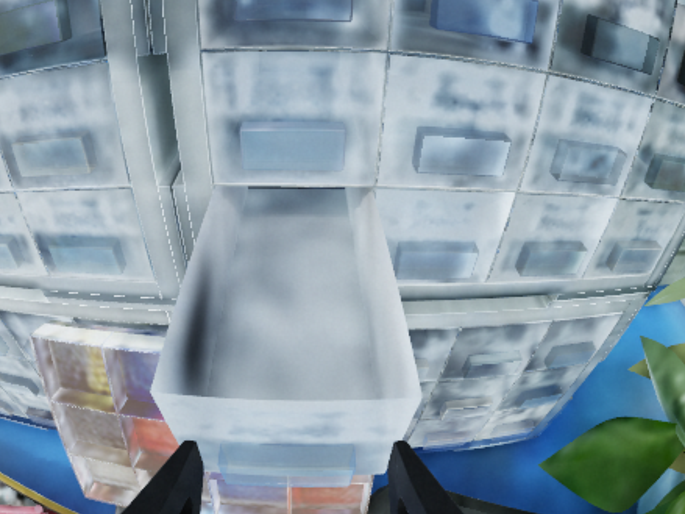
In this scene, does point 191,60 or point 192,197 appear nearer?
point 191,60

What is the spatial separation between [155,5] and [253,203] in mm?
138

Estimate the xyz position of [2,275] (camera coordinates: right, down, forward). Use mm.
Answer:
(-184, 14, 167)

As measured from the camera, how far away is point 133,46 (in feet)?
0.358

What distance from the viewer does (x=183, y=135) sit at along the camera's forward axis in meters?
0.133

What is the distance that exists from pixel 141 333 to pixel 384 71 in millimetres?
171

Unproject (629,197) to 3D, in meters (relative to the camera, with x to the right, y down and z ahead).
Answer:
(0.144, -0.026, 0.167)

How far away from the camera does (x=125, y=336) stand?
0.187 meters

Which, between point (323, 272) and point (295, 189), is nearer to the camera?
point (323, 272)

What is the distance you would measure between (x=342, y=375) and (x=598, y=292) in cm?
16.5

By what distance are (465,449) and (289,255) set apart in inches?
10.27

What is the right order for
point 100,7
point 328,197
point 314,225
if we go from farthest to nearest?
point 328,197 → point 314,225 → point 100,7

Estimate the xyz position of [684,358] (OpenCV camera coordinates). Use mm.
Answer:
(227, 70, 198)

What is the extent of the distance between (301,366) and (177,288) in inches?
2.93

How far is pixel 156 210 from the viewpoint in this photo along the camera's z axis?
15.2 cm

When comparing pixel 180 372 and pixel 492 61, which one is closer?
pixel 180 372

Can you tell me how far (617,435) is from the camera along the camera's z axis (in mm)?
179

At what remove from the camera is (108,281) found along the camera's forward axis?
175mm

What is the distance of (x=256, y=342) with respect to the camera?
0.155 meters

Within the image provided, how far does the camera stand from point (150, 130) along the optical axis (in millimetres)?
132

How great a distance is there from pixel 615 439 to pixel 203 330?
0.731ft

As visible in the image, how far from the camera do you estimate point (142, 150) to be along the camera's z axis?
134 mm

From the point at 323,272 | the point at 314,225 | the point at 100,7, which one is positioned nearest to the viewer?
the point at 100,7
